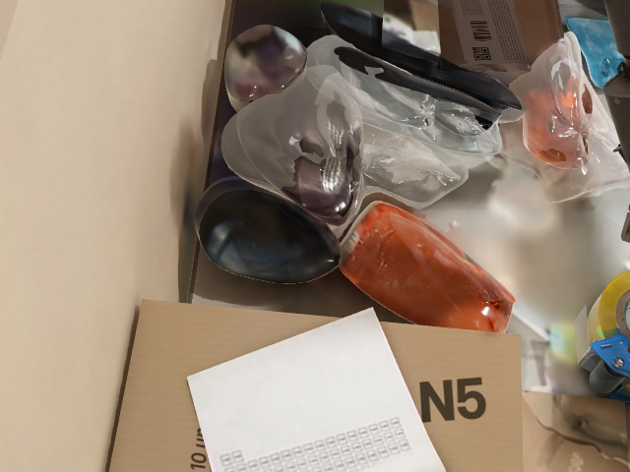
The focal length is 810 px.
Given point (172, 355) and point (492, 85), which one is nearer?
point (172, 355)

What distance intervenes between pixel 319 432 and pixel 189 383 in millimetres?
128

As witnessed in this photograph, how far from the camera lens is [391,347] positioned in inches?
30.23

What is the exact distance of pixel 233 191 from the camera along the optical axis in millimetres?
965

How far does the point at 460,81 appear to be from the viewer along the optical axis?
101.1 centimetres

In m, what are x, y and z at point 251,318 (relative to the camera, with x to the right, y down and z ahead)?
(-0.061, 0.079, 0.783)

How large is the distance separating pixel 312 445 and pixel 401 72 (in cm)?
50.3

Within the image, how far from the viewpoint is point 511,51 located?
101.8 cm

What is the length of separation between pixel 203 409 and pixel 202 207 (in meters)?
0.305

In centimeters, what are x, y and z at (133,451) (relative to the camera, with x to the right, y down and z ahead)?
(-16.2, 19.3, 72.5)

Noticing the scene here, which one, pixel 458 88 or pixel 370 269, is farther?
pixel 458 88

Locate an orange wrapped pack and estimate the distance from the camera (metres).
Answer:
(430, 285), 0.896 metres

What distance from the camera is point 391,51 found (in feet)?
3.396

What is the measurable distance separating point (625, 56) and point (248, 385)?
0.424 m

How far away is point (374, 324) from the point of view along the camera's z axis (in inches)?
30.29

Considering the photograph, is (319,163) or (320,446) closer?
(320,446)

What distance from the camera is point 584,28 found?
3.598ft

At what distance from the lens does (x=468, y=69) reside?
1013 millimetres
